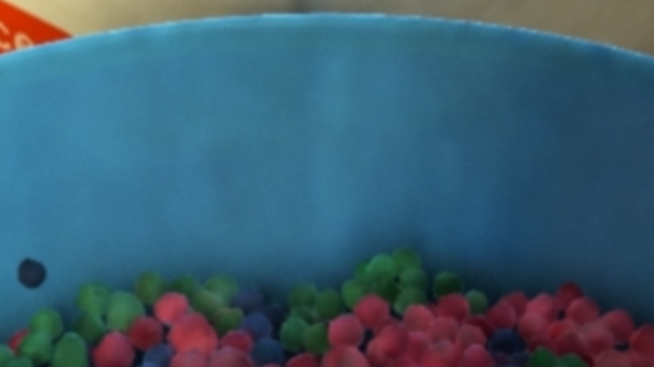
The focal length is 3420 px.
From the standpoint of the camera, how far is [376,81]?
40.4cm

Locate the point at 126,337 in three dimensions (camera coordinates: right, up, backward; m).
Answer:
(-0.024, -0.018, -0.404)

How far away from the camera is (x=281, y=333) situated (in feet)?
1.32

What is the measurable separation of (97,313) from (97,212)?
1.2cm

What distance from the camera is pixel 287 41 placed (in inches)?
15.91

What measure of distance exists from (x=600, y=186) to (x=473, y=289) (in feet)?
0.07

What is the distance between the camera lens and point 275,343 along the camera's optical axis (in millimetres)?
402

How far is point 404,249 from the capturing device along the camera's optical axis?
40.6 centimetres

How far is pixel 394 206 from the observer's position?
16.02 inches

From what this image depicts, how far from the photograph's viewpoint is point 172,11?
0.44 meters

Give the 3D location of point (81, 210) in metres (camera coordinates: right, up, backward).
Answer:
(-0.029, -0.003, -0.405)

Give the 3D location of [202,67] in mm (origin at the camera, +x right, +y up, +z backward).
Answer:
(-15, 14, -405)

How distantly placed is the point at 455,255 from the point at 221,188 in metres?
0.03

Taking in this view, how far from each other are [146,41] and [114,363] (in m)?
0.04

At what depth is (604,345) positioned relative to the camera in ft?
1.29

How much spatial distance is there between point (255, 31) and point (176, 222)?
25 mm

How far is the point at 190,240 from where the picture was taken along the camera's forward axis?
40.9cm
